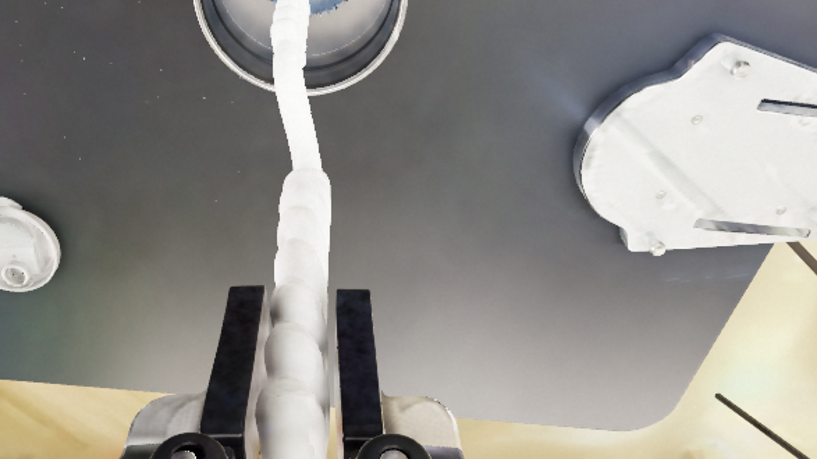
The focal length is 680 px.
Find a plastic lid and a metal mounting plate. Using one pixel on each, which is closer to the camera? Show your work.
Plastic lid: at (10, 231), depth ≈ 59.3 cm
Metal mounting plate: at (643, 143), depth ≈ 53.1 cm
Depths: 53.1 < 59.3
Answer: metal mounting plate
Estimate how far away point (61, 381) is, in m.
0.72
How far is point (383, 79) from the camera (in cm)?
52.5
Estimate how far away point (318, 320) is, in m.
0.13
